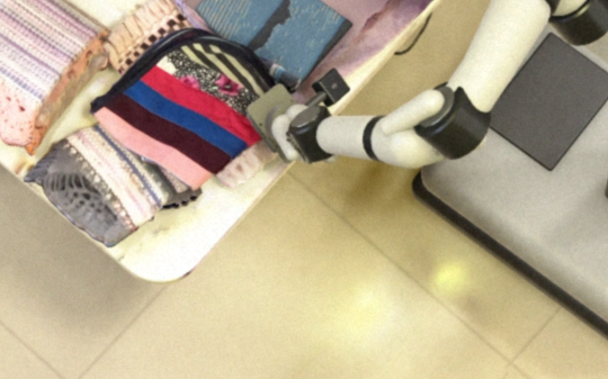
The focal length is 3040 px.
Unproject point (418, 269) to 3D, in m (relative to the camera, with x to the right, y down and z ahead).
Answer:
(0.198, 0.139, 5.278)

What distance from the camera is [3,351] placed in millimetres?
5251

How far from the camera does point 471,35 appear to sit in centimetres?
539.4

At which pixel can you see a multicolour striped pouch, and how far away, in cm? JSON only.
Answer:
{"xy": [197, 102], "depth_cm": 452.2}

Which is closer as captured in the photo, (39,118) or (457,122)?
(457,122)

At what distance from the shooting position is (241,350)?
5244 millimetres

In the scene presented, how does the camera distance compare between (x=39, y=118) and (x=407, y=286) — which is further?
(x=407, y=286)

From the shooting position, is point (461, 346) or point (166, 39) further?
point (461, 346)

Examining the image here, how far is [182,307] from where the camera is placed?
17.279ft

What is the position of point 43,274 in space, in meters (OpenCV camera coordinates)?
(-0.454, 0.149, 5.287)

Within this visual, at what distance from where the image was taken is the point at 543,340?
523.9 centimetres

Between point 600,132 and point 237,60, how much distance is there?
0.842 metres

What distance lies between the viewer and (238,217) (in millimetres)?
4554

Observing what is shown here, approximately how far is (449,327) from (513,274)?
14.6 cm

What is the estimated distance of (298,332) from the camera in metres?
5.251

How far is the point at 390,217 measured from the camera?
5.304 meters

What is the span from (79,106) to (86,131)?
8.8 cm

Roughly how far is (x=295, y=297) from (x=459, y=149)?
1.305m
